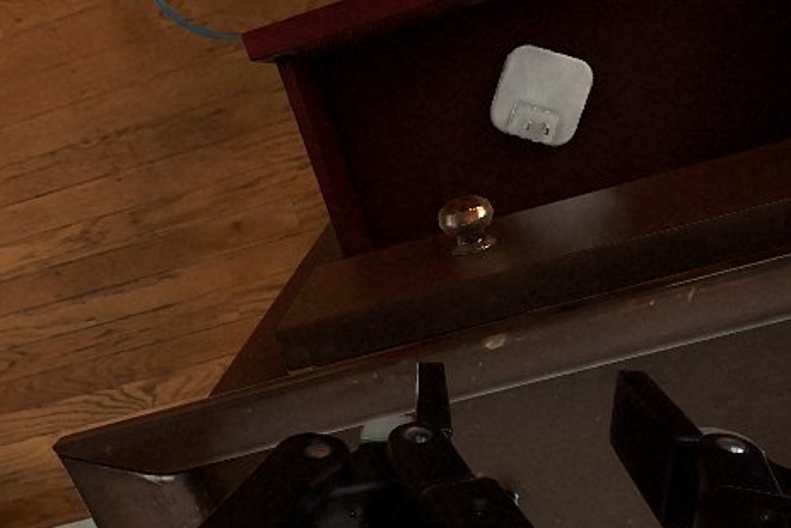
The white power adapter has a width of six centimetres.
Along the camera's viewing axis, the white power adapter is forty-two centimetres out.
